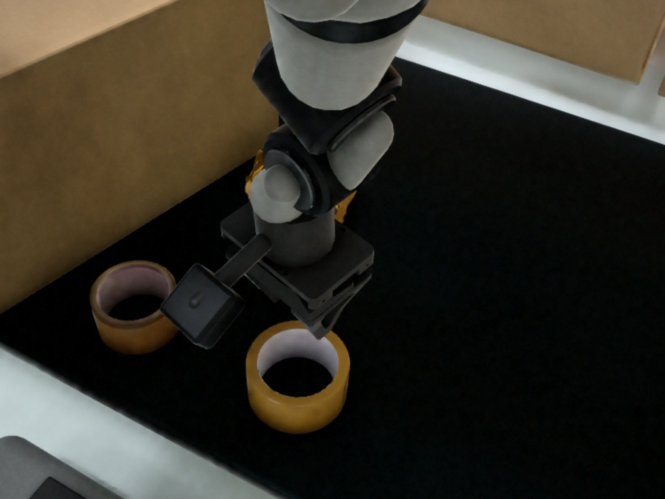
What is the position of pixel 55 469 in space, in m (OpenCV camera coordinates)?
(-0.442, 0.352, 1.169)

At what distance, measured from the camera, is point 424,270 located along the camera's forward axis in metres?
0.816

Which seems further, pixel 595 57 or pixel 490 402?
pixel 595 57

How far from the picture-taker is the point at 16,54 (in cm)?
62.4

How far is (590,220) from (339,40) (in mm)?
711

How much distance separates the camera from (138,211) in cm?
82.2

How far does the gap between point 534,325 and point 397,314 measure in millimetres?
145

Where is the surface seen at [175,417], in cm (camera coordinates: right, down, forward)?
(-14.6, 15.6, 68.0)

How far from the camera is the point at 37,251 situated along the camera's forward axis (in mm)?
740

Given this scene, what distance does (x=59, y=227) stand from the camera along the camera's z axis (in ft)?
2.440

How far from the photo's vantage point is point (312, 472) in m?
0.650

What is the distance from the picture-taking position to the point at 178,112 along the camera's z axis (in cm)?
78.4

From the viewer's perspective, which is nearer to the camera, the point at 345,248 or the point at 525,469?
the point at 345,248

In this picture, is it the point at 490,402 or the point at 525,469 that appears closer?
the point at 525,469

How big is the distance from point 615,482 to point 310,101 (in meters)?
0.494

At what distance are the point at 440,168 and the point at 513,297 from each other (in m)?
0.216

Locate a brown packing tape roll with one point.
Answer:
[122, 332]

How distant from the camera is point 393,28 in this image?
24.0cm
